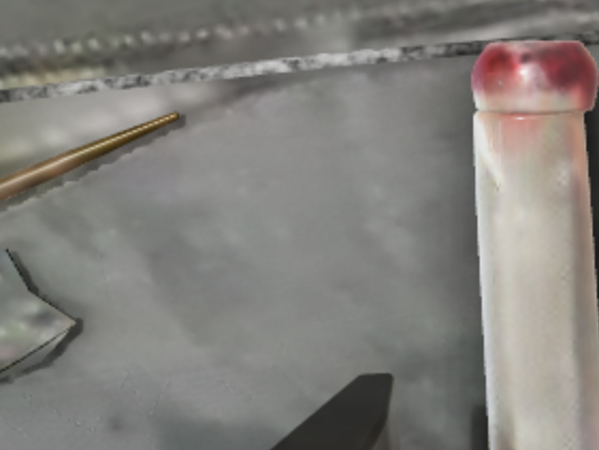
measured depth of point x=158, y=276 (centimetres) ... 13.9
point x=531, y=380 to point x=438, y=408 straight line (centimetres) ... 2.2
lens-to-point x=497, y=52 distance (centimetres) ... 11.3
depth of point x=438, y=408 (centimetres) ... 13.7
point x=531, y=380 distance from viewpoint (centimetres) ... 11.7
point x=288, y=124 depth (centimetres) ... 13.2
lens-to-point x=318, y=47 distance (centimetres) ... 13.3
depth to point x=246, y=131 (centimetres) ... 13.3
